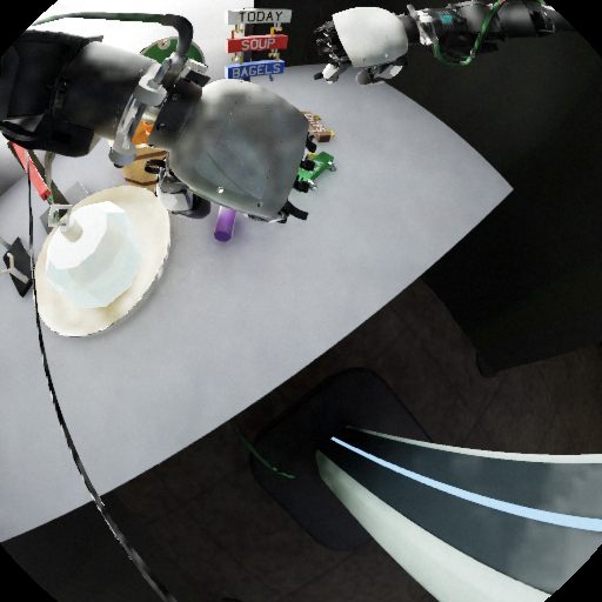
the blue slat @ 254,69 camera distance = 26.6 cm
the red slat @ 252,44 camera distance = 22.6 cm
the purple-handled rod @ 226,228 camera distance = 26.2 cm
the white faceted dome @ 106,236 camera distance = 20.1 cm
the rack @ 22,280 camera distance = 21.1 cm
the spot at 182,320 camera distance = 24.8 cm
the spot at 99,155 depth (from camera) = 31.8 cm
